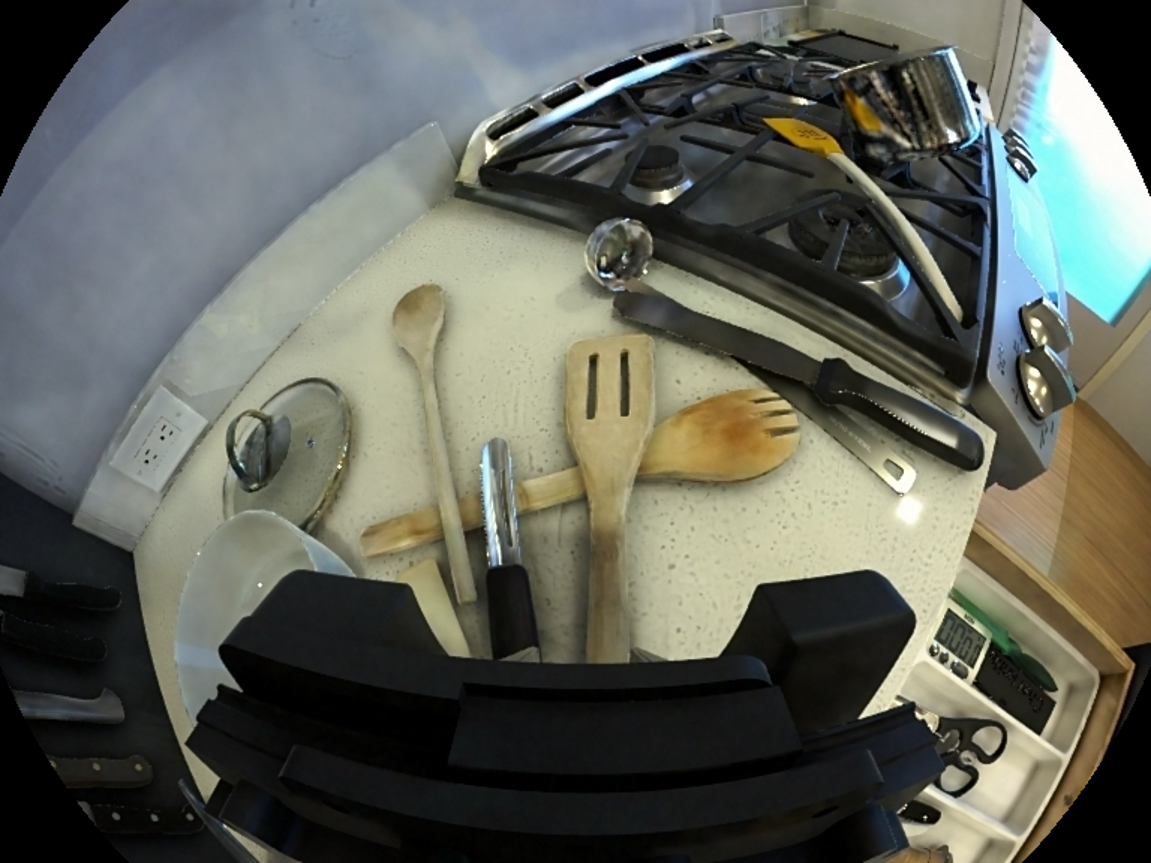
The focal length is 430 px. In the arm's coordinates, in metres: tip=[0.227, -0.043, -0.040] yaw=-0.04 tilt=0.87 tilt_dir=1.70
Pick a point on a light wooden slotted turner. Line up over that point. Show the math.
Light wooden slotted turner: at (603, 441)
Going straight down, the gripper lands at: (606, 654)
Gap right in the picture ~ -0.002 m
Gap up in the picture ~ 0.117 m
Picture right, in the arm's axes = (cos(yaw), sin(yaw)) = (cos(-0.04), sin(-0.04)) = (0.999, -0.040)
Picture up, in the arm's axes = (-sin(yaw), cos(yaw)) = (0.040, 0.999)
Move = gap right * picture right + gap up * picture up = -0.002 * (0.999, -0.040) + 0.117 * (0.040, 0.999) = (0.003, 0.117) m
Goal = tip + move = (0.227, -0.043) + (0.003, 0.117) = (0.230, 0.074) m
Length of the move = sqrt(0.003**2 + 0.117**2) = 0.117 m
Lined up before moving (within 0.02 m)? 0.117 >= 0.02, so no
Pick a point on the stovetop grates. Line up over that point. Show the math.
Stovetop grates: at (955, 343)
Going straight down, the gripper lands at: (606, 654)
Gap right in the picture ~ 0.239 m
Gap up in the picture ~ 0.152 m
Picture right, in the arm's axes = (cos(yaw), sin(yaw)) = (cos(-0.04), sin(-0.04)) = (0.999, -0.040)
Picture up, in the arm's axes = (-sin(yaw), cos(yaw)) = (0.040, 0.999)
Move = gap right * picture right + gap up * picture up = 0.239 * (0.999, -0.040) + 0.152 * (0.040, 0.999) = (0.245, 0.142) m
Goal = tip + move = (0.227, -0.043) + (0.245, 0.142) = (0.472, 0.099) m
Length of the move = sqrt(0.245**2 + 0.142**2) = 0.283 m
Lined up before moving (within 0.02 m)? 0.283 >= 0.02, so no
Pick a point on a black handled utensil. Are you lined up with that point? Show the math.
Black handled utensil: at (507, 616)
Going straight down, the gripper lands at: (606, 654)
Gap right in the picture ~ -0.051 m
Gap up in the picture ~ 0.019 m
Picture right, in the arm's axes = (cos(yaw), sin(yaw)) = (cos(-0.04), sin(-0.04)) = (0.999, -0.040)
Picture up, in the arm's axes = (-sin(yaw), cos(yaw)) = (0.040, 0.999)
Move = gap right * picture right + gap up * picture up = -0.051 * (0.999, -0.040) + 0.019 * (0.040, 0.999) = (-0.050, 0.021) m
Goal = tip + move = (0.227, -0.043) + (-0.050, 0.021) = (0.177, -0.022) m
Length of the move = sqrt((-0.050)**2 + 0.021**2) = 0.054 m
Lined up (within 0.02 m)? 0.054 >= 0.02, so no
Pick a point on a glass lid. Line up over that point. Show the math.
Glass lid: at (309, 460)
Going straight down, the gripper lands at: (606, 654)
Gap right in the picture ~ -0.233 m
Gap up in the picture ~ 0.122 m
Picture right, in the arm's axes = (cos(yaw), sin(yaw)) = (cos(-0.04), sin(-0.04)) = (0.999, -0.040)
Picture up, in the arm's axes = (-sin(yaw), cos(yaw)) = (0.040, 0.999)
Move = gap right * picture right + gap up * picture up = -0.233 * (0.999, -0.040) + 0.122 * (0.040, 0.999) = (-0.228, 0.131) m
Goal = tip + move = (0.227, -0.043) + (-0.228, 0.131) = (-0.001, 0.088) m
Length of the move = sqrt((-0.228)**2 + 0.131**2) = 0.263 m
Lined up before moving (within 0.02 m)? 0.263 >= 0.02, so no
